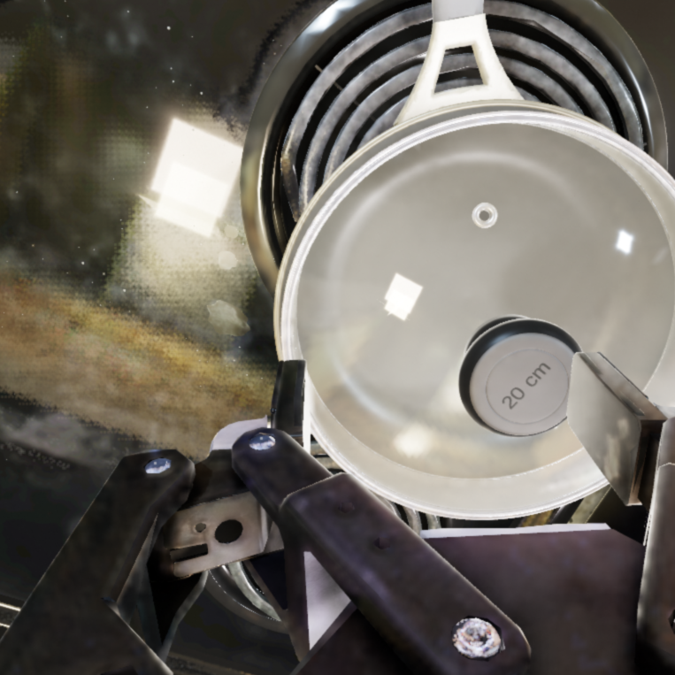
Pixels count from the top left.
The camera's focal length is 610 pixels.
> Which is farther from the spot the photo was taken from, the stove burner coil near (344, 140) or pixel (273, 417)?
The stove burner coil near (344, 140)
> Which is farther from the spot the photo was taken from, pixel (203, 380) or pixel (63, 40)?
Pixel (203, 380)
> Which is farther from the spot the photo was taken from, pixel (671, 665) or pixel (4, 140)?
Pixel (4, 140)
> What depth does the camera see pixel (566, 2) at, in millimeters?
296 mm
